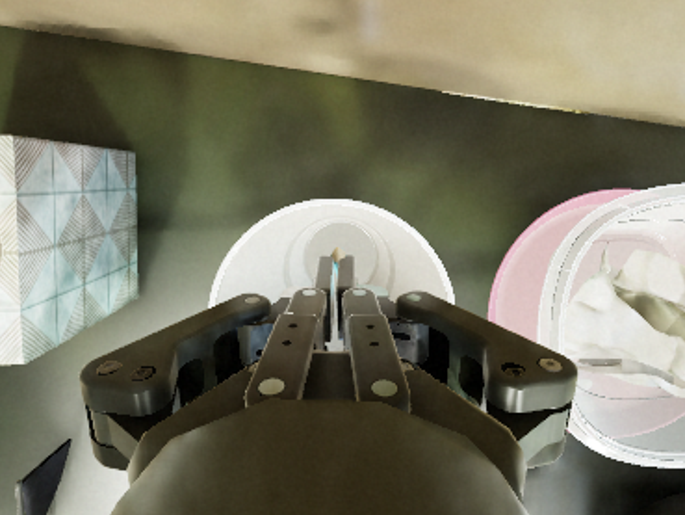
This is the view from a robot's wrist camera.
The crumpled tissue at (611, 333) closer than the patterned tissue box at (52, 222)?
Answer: Nope
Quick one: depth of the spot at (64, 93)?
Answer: Approx. 33.9 cm
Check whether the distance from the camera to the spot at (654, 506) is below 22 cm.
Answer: Nope
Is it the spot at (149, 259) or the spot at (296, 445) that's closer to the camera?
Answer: The spot at (296, 445)
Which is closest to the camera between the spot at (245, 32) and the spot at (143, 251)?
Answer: The spot at (245, 32)
